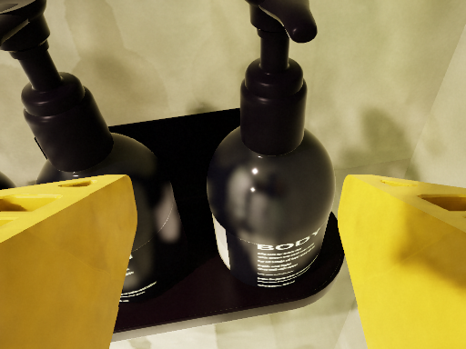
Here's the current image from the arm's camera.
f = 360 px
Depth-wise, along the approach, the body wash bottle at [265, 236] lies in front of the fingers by 5.8 centimetres.
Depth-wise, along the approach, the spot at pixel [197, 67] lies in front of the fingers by 12.9 centimetres.
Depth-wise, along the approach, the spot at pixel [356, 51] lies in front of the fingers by 14.2 centimetres.
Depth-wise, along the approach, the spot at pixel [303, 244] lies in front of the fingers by 6.5 centimetres.
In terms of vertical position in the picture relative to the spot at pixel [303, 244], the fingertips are further up.
